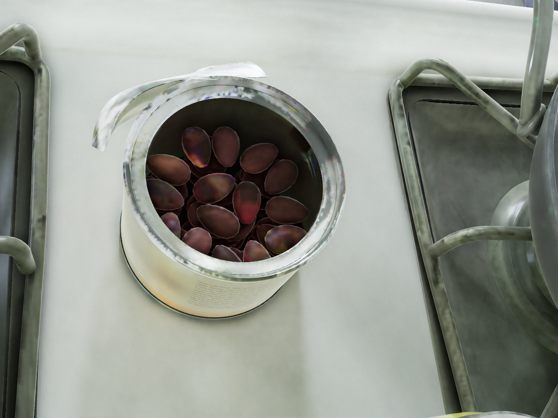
**What's the range from the camera to the point at 463,373? Report lengths in centimeters. Reply in plain English.**
Around 29.3 cm.

**Depth of the point at 124,115 from the viewer? Report lengths in centimeters. Reply in plain English.**
25.6 cm.

**From this vantage point, how far off is the reddish-brown oval food at 226,228? Report lengths in centimeters. Reply in plain English.**
25.6 cm.

**Find the distance between the grate at 25,392 and the camera. Report lengths in centimeters. Reply in plain English.**
Its depth is about 24.1 cm.

**What is the distance between the grate at 25,392 and the reddish-brown oval food at 226,228, measured point to point? Report lengths in centimeters. Reply in plain English.**
About 9.9 cm apart.

**Between the point at 6,244 and the point at 254,68, how far is it? Report lengths in centimeters. Reply in plain English.**
It's about 11.8 cm.

**how far is it the point at 171,281 to the point at 227,236
Report lengths in centimeters. Reply in plain English.**
Roughly 3.0 cm in a straight line.

